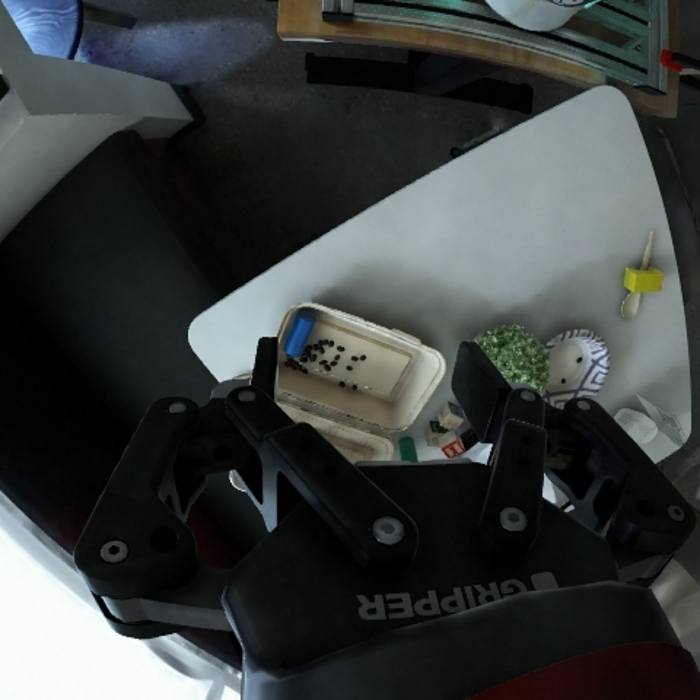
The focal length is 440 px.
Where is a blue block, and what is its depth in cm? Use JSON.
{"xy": [296, 350], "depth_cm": 61.4}
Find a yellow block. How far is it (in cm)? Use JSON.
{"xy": [639, 282], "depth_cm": 49.6}
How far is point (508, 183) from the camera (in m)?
0.496
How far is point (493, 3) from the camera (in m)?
0.353
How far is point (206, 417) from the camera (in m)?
0.117
